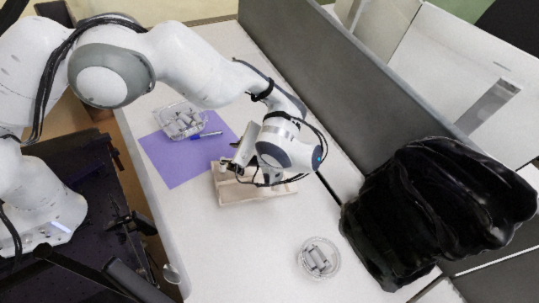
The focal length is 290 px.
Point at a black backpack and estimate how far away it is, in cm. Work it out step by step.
Position in the image: (402, 225)
Endpoints: (363, 265), (498, 161)
Size in pixels = sqrt((498 - 363)^2 + (265 - 161)^2) = 170 px
Physical size: about 49.2 cm
Depth = focal length * physical size / size in pixels = 290 * 49.2 / 170 = 83.9 cm
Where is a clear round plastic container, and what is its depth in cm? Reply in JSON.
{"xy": [303, 269], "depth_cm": 86.5}
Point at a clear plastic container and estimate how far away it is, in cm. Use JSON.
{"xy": [168, 118], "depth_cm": 108.1}
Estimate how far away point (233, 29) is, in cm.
160.1
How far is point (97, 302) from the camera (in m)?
0.74
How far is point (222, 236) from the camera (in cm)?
92.0
